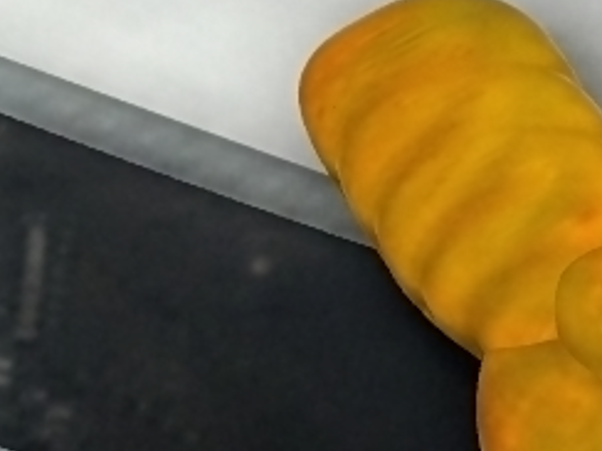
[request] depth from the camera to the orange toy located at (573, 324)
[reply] It's roughly 0.605 metres from the lens.
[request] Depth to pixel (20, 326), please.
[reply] Roughly 0.635 metres.
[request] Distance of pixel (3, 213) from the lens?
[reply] Looks like 0.644 metres.
